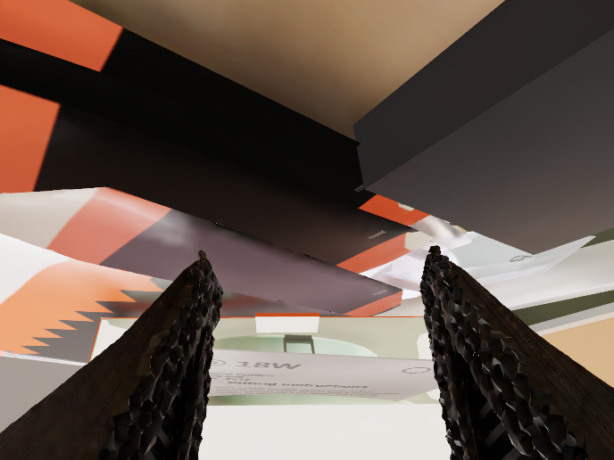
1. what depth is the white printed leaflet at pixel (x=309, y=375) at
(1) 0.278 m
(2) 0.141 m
(2) 0.141 m
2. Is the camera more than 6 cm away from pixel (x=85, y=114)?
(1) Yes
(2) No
(1) Yes
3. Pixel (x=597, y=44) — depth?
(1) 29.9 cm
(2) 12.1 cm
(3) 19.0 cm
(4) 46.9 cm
(2) 12.1 cm
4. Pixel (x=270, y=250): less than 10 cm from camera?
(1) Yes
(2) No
(2) No
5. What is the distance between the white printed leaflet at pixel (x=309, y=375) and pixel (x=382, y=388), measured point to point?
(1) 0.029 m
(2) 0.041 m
(2) 0.041 m
